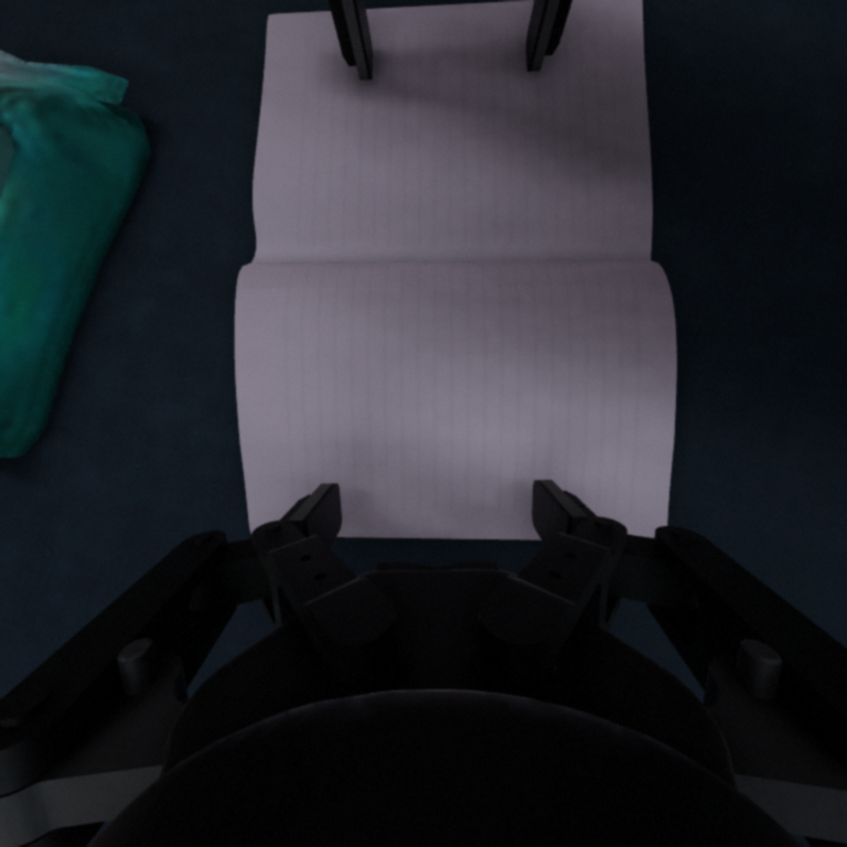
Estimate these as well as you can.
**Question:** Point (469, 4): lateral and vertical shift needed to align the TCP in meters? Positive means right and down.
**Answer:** [0.018, -0.258]

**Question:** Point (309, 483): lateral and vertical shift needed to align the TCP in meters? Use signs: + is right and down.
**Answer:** [-0.064, -0.001]

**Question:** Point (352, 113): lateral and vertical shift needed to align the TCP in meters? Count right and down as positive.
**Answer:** [-0.047, -0.195]

